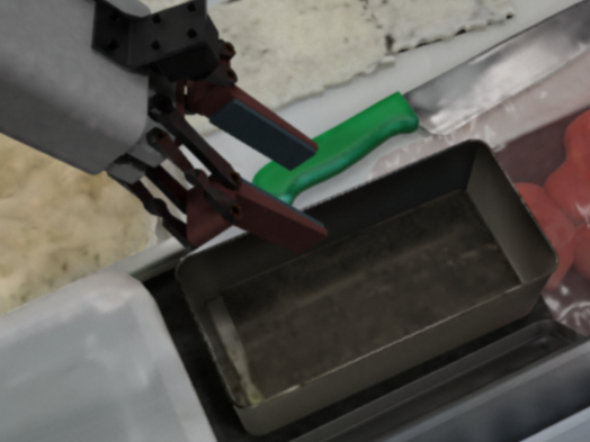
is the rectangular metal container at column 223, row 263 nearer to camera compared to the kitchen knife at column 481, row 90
Yes
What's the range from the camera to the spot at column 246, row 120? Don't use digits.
Forty-six centimetres
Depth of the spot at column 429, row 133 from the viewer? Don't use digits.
Sixty-eight centimetres
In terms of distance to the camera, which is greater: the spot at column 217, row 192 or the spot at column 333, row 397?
The spot at column 333, row 397
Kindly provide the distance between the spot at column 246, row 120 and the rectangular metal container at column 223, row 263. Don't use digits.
Sixteen centimetres
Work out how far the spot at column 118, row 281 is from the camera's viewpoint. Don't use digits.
Fifty-two centimetres
